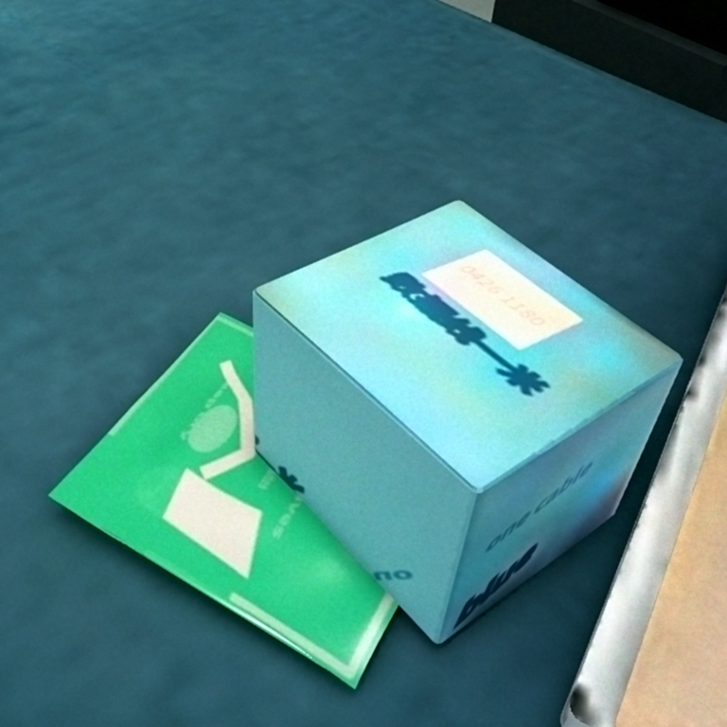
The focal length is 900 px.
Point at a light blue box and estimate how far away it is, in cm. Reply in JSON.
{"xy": [533, 443], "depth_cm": 19.3}
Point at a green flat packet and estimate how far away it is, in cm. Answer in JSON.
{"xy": [265, 563], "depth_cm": 24.0}
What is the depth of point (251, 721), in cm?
22.0
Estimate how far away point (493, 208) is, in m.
0.356
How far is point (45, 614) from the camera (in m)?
0.241
